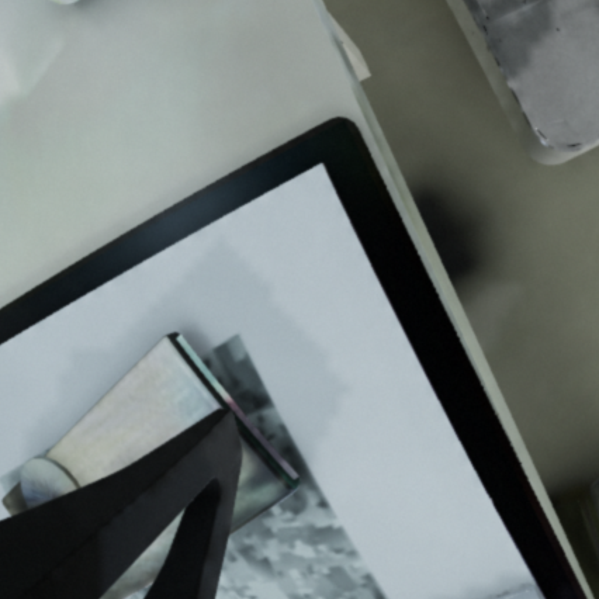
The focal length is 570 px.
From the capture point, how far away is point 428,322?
0.646 feet

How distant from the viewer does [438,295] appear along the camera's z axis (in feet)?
0.64

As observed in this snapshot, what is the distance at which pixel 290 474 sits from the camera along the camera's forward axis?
0.698ft

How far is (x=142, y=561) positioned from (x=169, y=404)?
86mm

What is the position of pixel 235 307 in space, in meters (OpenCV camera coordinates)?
(-0.024, 0.003, 0.217)

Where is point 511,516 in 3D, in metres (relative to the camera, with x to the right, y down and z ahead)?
(0.076, 0.086, 0.198)

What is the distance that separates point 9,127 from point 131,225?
0.09m

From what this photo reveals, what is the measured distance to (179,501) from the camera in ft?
0.30

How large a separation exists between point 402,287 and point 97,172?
0.460ft

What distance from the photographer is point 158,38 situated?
0.22 metres

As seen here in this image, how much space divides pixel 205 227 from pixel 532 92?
53.0cm

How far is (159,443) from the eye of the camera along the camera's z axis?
0.741 ft

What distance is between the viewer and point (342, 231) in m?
0.20

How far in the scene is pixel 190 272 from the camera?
0.22 meters

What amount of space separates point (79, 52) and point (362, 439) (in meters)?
0.21

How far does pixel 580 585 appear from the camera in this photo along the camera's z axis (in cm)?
19.4

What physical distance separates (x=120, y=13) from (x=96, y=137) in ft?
0.18

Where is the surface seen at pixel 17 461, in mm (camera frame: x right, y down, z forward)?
(-151, 91, 275)
